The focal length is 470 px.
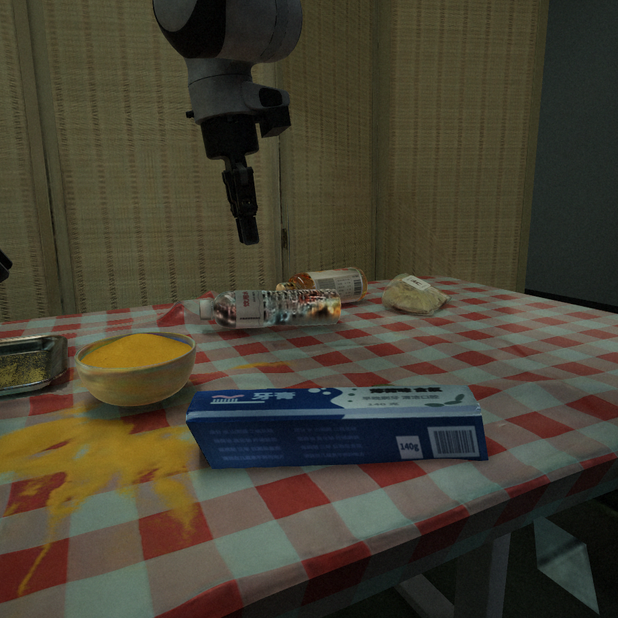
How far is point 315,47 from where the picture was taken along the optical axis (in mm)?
1060

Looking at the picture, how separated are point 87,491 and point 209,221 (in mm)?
737

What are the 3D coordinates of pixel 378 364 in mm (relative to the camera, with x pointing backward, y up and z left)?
(-578, -67, -85)

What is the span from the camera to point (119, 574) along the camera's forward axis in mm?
259

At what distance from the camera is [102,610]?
9.22 inches

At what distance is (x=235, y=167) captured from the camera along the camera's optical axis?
24.51 inches

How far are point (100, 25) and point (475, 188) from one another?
1080mm

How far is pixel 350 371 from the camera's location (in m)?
0.549

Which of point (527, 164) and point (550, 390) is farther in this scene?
point (527, 164)

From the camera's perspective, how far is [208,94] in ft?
1.970

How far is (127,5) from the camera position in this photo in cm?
87.9

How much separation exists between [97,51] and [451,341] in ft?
2.754

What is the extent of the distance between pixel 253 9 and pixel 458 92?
3.436 ft

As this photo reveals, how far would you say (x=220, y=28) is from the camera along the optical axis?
19.04 inches

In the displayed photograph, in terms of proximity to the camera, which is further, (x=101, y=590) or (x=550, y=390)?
(x=550, y=390)

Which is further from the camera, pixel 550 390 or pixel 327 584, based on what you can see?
pixel 550 390

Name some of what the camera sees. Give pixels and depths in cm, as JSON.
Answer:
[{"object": "silver metal tray", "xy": [6, 365], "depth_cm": 56.8}, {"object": "water bottle", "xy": [237, 315], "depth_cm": 68.2}, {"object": "toothpaste box", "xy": [350, 425], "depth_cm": 35.4}]

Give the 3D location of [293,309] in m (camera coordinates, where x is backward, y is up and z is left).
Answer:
(-0.700, 0.000, 0.023)
